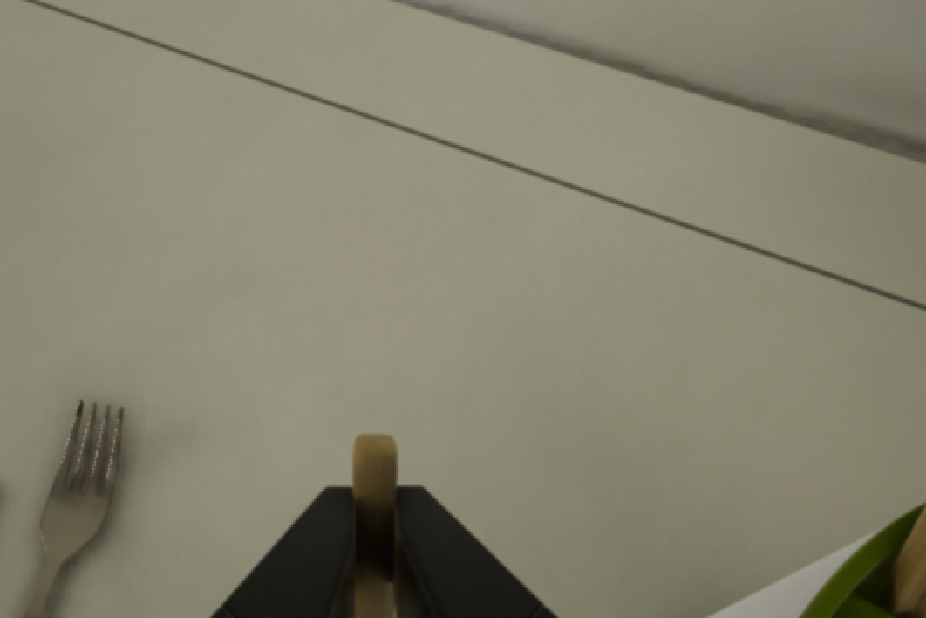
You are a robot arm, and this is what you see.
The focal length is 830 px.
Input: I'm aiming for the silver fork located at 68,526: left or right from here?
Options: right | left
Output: left
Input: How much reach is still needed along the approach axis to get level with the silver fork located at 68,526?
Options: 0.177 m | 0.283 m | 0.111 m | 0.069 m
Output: 0.177 m
